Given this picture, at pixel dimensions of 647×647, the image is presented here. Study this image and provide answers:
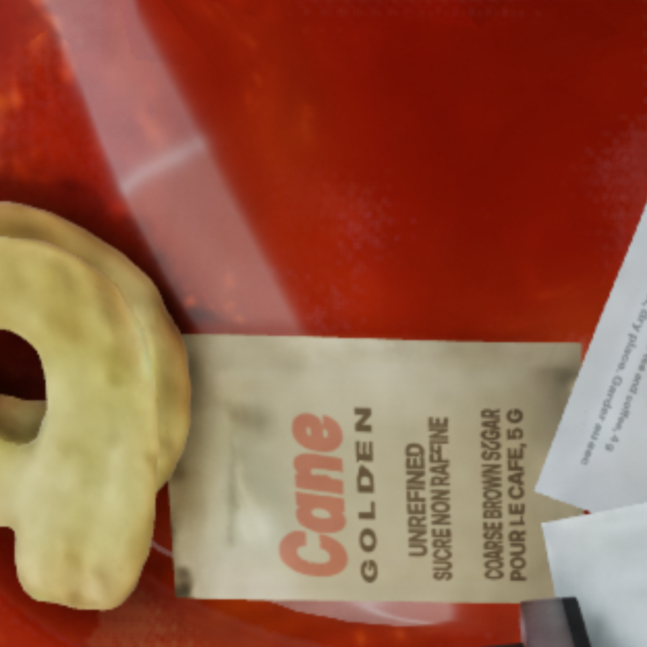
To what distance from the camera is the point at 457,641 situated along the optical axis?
8.06 inches

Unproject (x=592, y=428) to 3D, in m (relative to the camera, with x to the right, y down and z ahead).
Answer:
(0.039, 0.015, 0.198)

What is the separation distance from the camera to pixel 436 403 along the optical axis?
0.196 meters

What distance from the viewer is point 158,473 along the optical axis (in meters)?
0.193

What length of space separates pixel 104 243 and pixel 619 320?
0.073m

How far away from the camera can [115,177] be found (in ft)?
0.642

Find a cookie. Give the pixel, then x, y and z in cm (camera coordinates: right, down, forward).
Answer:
(71,289), at (-3.3, -0.4, 18.3)

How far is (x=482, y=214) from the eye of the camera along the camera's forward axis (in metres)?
0.195

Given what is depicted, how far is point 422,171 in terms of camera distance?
194mm

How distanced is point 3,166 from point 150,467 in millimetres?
47

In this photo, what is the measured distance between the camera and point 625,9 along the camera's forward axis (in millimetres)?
190

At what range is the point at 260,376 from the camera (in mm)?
197

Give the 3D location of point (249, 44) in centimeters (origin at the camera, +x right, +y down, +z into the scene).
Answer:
(-1.0, -3.8, 19.2)
